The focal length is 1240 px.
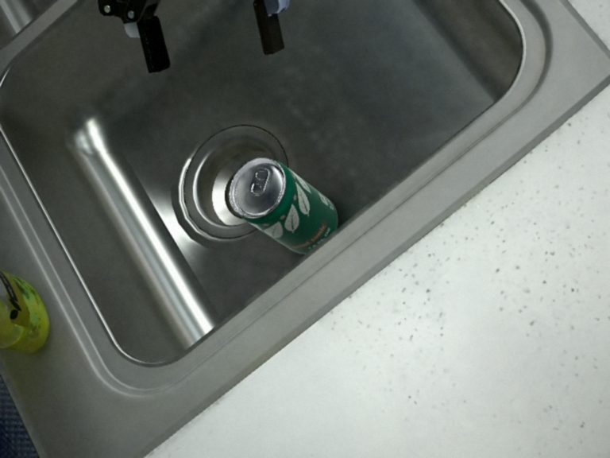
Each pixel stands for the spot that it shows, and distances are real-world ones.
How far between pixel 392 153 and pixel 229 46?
8.56 inches

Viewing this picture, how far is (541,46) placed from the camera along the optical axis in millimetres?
943

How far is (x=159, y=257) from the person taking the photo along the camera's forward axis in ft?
3.869

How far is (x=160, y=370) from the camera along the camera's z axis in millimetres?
1008

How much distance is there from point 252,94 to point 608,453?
52.3cm

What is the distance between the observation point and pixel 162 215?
1198mm

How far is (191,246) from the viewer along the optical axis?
1176 mm

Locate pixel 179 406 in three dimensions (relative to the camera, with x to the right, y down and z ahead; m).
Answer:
(-0.100, 0.141, 0.982)

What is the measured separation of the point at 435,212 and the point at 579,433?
197 millimetres

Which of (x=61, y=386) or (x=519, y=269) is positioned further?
(x=61, y=386)

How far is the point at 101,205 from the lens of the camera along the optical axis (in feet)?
3.944

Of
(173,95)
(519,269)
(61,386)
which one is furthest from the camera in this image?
(173,95)

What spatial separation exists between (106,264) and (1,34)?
0.336 meters

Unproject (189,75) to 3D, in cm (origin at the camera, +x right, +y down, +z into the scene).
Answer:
(-11.5, -15.3, 122.9)

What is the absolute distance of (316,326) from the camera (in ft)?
3.134

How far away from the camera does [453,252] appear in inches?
36.38

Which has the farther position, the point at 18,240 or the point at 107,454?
the point at 18,240
